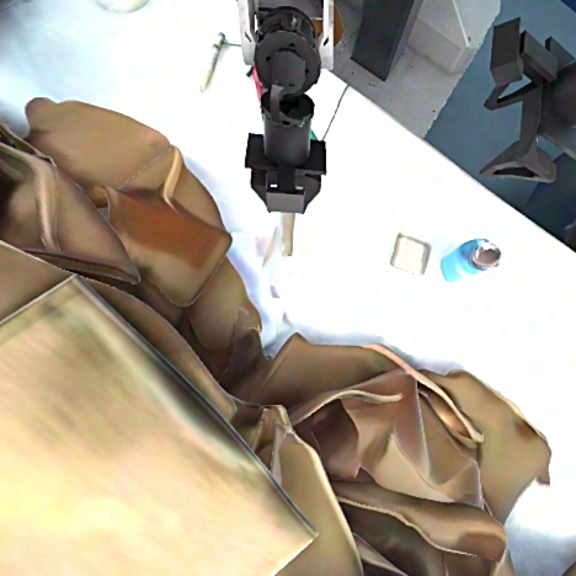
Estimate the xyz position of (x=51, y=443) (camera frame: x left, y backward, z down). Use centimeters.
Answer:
(15.7, -29.5, 10.9)

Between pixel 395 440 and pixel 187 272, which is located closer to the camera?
pixel 395 440

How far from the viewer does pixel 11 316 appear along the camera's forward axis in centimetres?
31.2

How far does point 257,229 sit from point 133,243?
0.593ft

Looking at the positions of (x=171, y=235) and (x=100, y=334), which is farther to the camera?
(x=171, y=235)

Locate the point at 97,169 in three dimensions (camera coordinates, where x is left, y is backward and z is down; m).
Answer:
(0.214, -0.514, -0.139)

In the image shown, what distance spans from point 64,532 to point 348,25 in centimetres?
134.6

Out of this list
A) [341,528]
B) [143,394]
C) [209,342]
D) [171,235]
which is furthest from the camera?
[209,342]

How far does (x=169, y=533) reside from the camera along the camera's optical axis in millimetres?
291

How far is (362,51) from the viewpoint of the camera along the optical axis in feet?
3.608

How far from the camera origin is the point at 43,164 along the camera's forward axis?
0.451 meters

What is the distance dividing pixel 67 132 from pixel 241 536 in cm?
51.6

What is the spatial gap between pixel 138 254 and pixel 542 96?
0.450 meters

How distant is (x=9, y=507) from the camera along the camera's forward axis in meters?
0.286

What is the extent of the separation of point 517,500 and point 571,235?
657mm

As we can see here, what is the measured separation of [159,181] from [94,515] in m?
0.348

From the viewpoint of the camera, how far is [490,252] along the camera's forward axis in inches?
18.52

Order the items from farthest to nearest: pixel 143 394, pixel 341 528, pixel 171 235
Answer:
pixel 171 235 > pixel 341 528 > pixel 143 394

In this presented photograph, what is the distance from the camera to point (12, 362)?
0.305 m

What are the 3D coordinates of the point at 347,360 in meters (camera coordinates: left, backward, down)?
(-0.085, -0.496, 0.097)

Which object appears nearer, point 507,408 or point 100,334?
point 100,334

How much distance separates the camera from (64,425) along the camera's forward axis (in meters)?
0.299

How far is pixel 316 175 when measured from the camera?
0.516m
